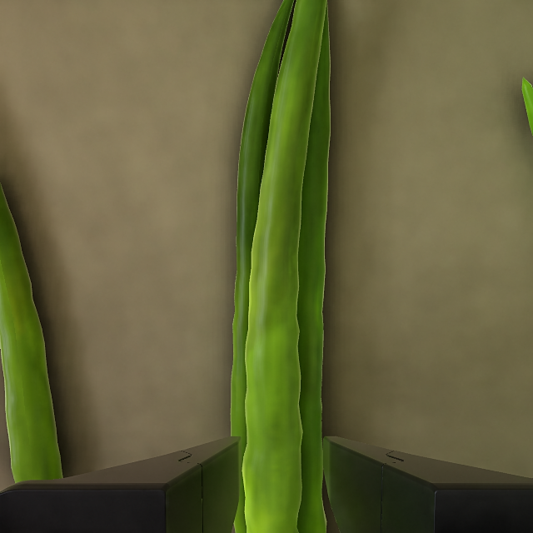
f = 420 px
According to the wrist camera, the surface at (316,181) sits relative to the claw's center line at 8.7 cm up.
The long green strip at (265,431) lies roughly 1.0 cm from the fingertips.
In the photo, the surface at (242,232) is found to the left of the gripper.
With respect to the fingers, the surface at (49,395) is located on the left.
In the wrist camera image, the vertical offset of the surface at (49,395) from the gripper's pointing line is 0.7 cm up.
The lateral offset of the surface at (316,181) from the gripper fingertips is 1.2 cm right.
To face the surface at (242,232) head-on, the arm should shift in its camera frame up.
